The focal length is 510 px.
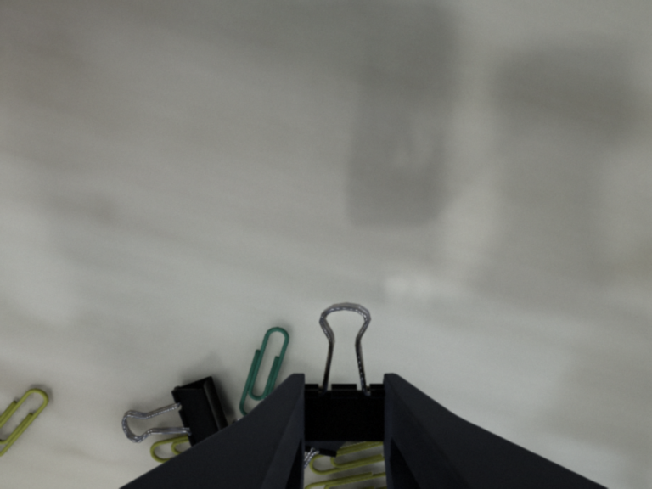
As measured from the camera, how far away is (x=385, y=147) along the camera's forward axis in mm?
134

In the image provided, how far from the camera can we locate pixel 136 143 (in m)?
0.134

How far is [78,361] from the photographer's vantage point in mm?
156

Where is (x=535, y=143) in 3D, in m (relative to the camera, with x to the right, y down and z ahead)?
(0.055, -0.026, 0.134)

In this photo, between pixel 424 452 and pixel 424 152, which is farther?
pixel 424 152

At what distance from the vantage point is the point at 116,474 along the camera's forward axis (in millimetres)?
170

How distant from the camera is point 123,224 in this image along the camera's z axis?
14.1 cm

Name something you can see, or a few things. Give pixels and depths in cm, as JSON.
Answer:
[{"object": "black binder clip", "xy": [201, 402], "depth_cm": 15.0}]

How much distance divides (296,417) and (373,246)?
2.55 inches

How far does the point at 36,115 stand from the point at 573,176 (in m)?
0.142

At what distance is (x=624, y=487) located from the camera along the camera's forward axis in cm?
17.1

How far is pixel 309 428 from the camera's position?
0.365 feet

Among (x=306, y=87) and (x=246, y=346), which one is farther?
(x=246, y=346)

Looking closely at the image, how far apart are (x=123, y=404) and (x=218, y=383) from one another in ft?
0.103

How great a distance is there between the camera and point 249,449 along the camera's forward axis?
65 mm

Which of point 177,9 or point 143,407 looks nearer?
point 177,9

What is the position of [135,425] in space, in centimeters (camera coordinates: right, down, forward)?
(-6.1, 5.8, 16.3)

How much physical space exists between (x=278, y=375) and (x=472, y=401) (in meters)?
0.061
